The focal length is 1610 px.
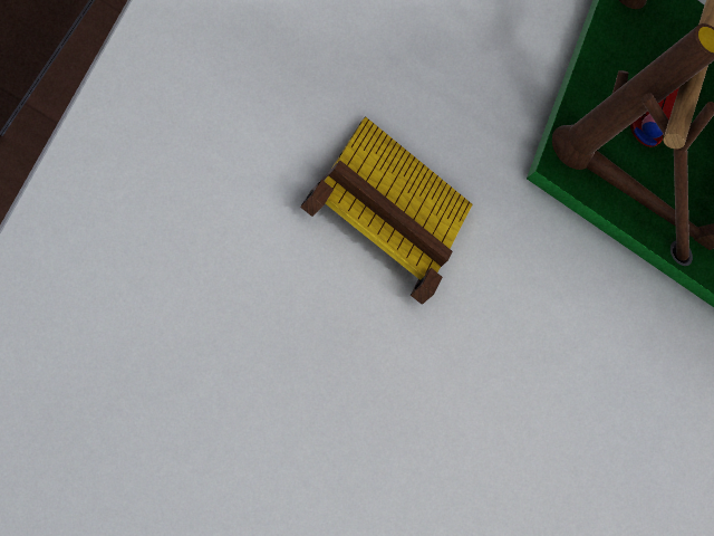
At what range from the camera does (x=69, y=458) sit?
87.9cm

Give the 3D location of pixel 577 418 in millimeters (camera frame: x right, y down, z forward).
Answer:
(146, 99, 1064)

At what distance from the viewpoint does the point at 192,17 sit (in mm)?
1042

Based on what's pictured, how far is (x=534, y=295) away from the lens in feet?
3.572

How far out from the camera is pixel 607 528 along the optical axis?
1039mm

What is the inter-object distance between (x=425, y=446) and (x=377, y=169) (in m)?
0.186

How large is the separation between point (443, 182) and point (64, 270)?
0.282m

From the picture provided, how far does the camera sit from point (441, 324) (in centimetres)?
104.0

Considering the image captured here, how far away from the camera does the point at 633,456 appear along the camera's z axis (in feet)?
3.523

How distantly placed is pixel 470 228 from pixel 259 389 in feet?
0.693

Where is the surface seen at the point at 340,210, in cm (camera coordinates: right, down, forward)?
(-1.0, -3.6, 101.7)

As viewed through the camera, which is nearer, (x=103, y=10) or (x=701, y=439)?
(x=701, y=439)

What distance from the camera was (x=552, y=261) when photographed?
3.638 ft

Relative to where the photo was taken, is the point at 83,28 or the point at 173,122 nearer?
the point at 173,122

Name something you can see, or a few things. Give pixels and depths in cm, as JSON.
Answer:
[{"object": "ridge pole", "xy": [682, 112], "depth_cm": 104.0}, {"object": "thatch", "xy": [414, 200], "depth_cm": 105.8}]

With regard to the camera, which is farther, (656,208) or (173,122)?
(656,208)

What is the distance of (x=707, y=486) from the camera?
1.095 meters

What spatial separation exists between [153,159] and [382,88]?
18.9 centimetres
